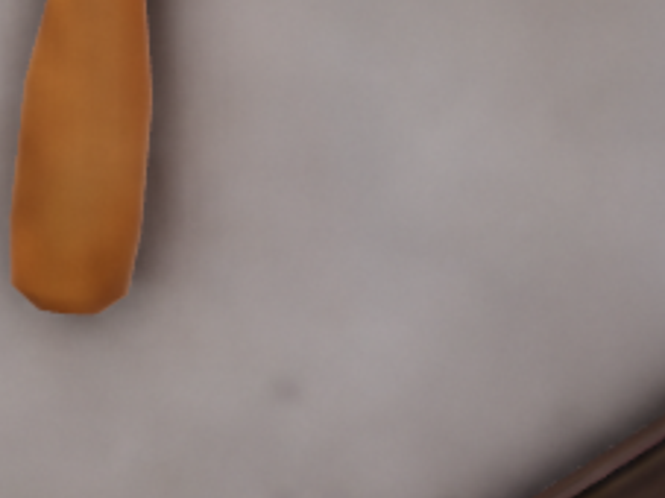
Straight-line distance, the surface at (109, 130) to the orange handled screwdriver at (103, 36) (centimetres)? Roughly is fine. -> 2 cm
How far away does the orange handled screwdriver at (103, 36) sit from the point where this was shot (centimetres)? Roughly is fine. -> 25 cm
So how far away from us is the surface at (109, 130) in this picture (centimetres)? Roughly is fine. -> 25 cm
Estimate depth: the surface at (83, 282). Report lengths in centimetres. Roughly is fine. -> 25 cm
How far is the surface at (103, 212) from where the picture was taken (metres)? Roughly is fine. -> 0.25 m
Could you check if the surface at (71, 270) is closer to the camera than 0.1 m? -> nope
